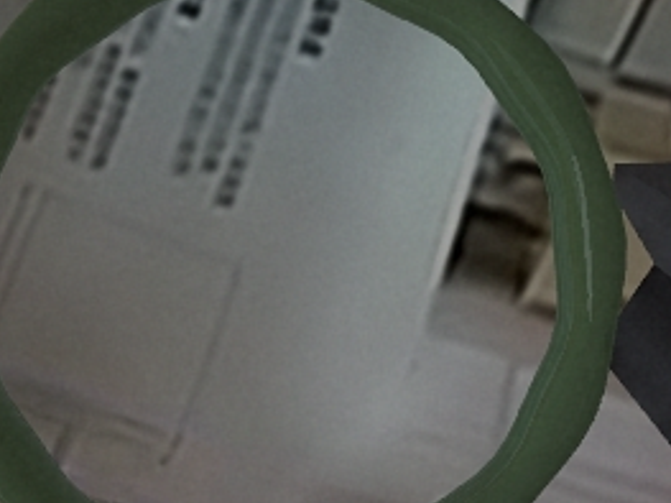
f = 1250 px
[INFO] real distance pixel (x=179, y=366) to pixel (x=608, y=95) (cm): 7.2
[INFO] camera depth of pixel (x=636, y=471) (cm): 16.9
[INFO] pixel (x=179, y=366) observed depth (cm): 17.2
[INFO] sensor-to-pixel (x=294, y=305) distance (cm): 17.4
[INFO] pixel (x=162, y=24) depth (from camera) (cm): 18.5
[INFO] range to pixel (x=608, y=95) (cm): 18.3
